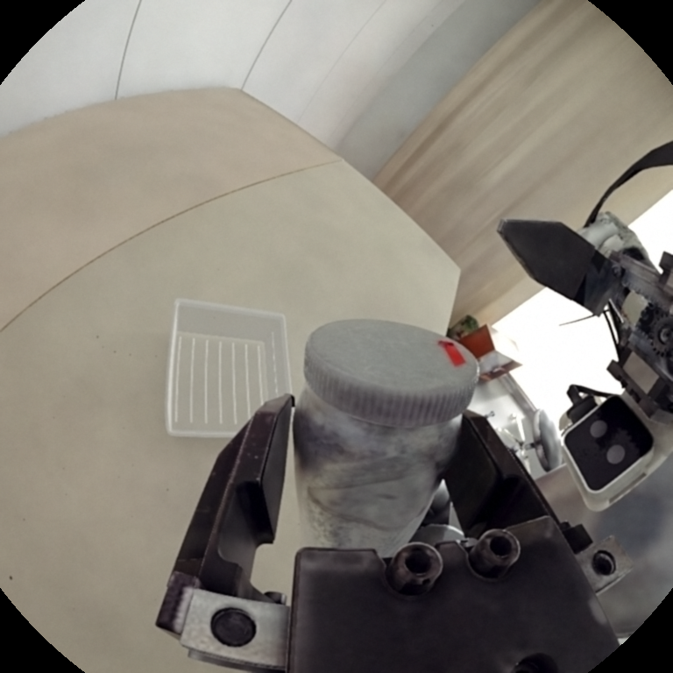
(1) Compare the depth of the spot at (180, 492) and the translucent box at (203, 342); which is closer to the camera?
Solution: The spot at (180, 492)
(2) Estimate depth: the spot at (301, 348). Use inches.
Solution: 11.9 in
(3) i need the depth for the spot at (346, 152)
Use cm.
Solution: 158.6 cm
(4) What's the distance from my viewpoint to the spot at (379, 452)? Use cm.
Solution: 6.4 cm
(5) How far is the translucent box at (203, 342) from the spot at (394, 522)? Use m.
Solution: 0.223 m
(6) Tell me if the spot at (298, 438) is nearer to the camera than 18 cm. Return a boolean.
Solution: True
